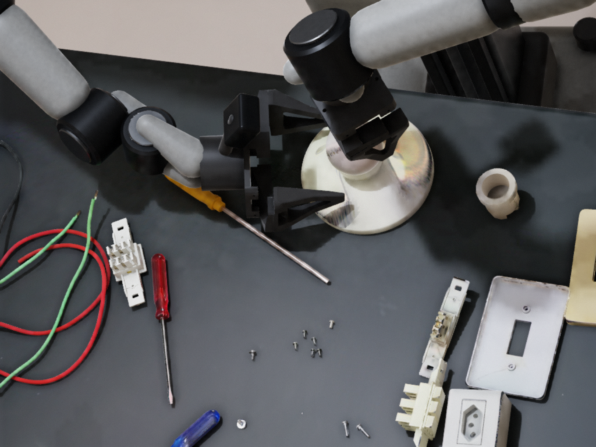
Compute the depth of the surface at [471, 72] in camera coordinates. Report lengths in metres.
2.41 m.
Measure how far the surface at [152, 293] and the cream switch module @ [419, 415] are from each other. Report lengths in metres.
0.34 m.
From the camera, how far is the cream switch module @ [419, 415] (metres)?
1.83 m.
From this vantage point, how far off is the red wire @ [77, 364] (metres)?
1.99 m.
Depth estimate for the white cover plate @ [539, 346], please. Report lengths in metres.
1.85 m.
